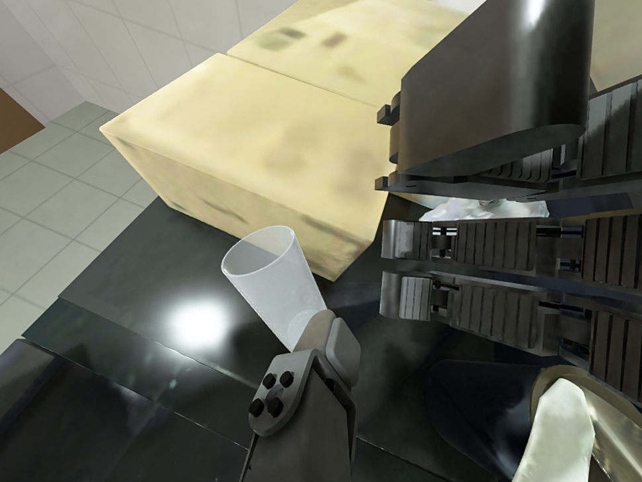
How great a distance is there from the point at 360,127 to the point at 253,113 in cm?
13.3

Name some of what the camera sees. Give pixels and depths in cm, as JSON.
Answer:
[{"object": "dark blue container", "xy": [495, 436], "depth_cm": 16.6}, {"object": "translucent glass", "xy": [285, 269], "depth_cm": 16.2}]

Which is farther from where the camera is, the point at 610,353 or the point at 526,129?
the point at 610,353

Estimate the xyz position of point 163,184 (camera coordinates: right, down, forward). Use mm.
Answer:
(-204, -72, 256)

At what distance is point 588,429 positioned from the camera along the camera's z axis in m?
0.13

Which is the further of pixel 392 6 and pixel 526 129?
pixel 392 6

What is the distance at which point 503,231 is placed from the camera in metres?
0.09

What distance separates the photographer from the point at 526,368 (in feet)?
0.58

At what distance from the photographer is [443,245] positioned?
118 millimetres

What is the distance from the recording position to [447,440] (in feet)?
0.76

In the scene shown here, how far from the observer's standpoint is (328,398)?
65 mm

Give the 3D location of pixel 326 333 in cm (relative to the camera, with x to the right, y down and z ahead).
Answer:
(0.2, 3.5, 7.8)

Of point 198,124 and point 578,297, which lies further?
point 198,124

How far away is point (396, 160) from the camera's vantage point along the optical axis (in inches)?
2.43

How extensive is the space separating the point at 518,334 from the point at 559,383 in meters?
0.13

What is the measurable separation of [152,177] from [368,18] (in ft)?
1.67

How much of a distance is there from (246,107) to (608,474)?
1.366ft

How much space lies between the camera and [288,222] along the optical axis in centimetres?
21.5
